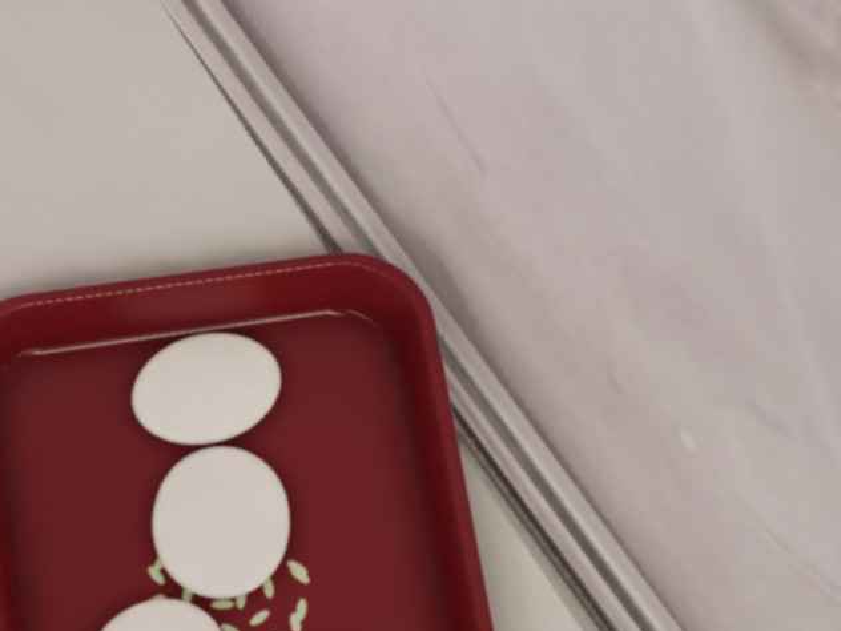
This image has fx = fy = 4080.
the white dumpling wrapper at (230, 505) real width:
0.05 metres
